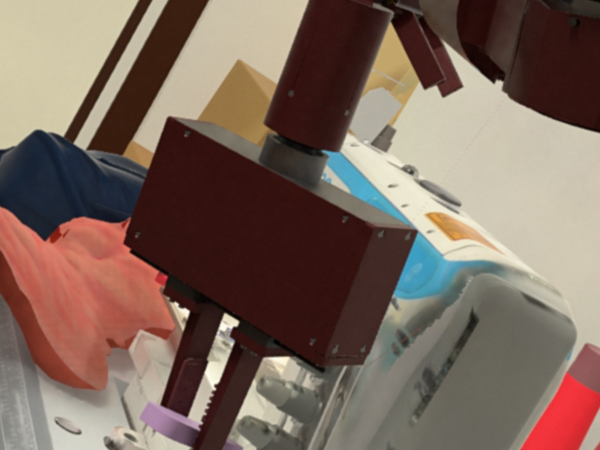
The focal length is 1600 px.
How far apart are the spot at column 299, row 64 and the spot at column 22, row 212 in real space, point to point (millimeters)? About 924 millimetres.
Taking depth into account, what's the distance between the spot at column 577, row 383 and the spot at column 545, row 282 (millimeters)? About 369 millimetres.
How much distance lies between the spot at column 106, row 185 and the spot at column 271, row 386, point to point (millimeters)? About 769 millimetres.
